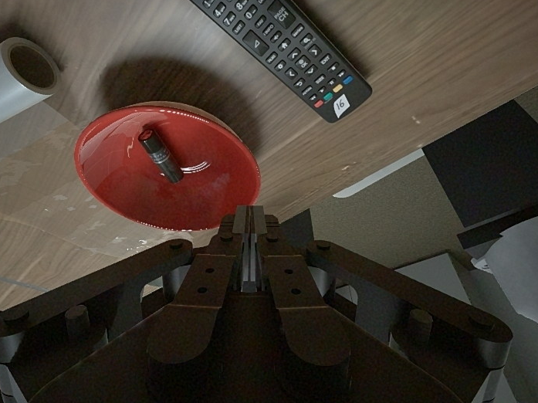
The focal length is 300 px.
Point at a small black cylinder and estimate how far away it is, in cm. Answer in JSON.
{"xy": [144, 137], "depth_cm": 27.5}
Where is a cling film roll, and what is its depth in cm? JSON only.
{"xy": [31, 71], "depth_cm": 24.6}
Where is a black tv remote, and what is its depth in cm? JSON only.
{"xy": [299, 54], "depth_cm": 21.7}
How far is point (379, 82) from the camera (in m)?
0.256
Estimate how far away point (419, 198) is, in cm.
172.5
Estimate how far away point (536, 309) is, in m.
0.361
